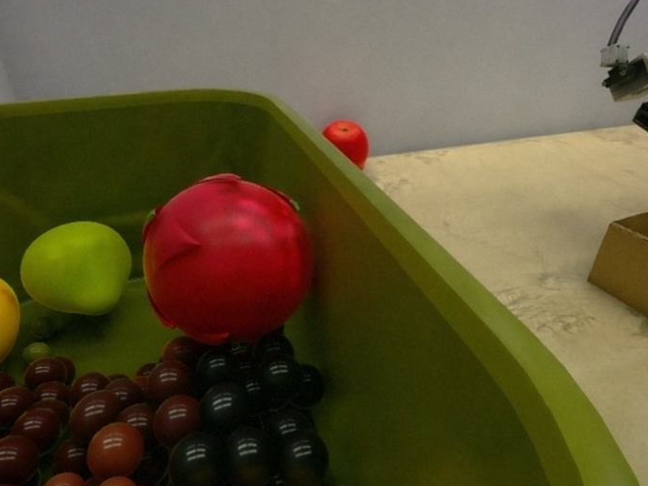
please estimate depth for the green fruit seen at (71, 263)
A. 46.0 cm
B. 26.5 cm
C. 79.9 cm
B
The surface at (578, 199) and the red fruit seen at (228, 263): which of them is farther from the lens?
A. the surface at (578, 199)
B. the red fruit seen at (228, 263)
A
Tell me how much more distant the surface at (321, 68) is than the surface at (614, 369).
A. 77.1 cm
B. 28.1 cm
C. 16.9 cm
D. 46.5 cm
B
Need depth of the surface at (384, 363) from the camera.
A. 14.0 cm
B. 5.3 cm
C. 3.2 cm
D. 8.6 cm
A
camera to the surface at (81, 410) distance pls
A. 5.4 cm
B. 9.8 cm
C. 18.0 cm
D. 2.9 cm
C
